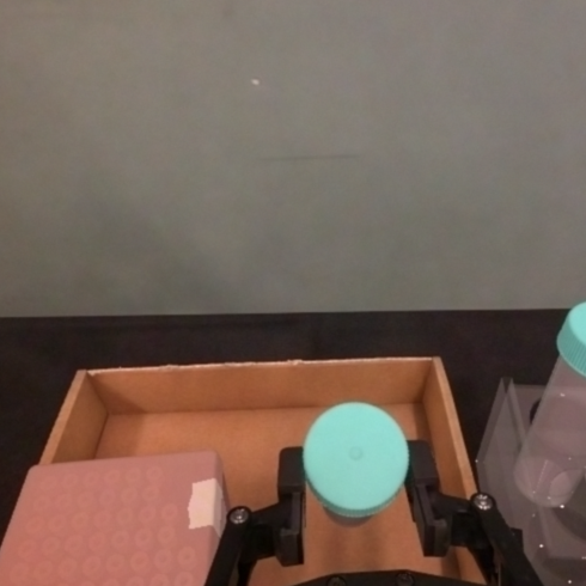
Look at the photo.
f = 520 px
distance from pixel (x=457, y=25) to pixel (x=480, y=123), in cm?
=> That's roughly 10.9 centimetres.
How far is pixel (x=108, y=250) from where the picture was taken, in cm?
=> Approximately 70.7 centimetres.
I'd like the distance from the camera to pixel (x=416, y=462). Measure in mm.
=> 163 millimetres.
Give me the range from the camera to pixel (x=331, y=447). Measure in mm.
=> About 167 millimetres from the camera.
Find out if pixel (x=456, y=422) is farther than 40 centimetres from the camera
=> No.
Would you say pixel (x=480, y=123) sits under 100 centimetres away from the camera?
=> Yes.
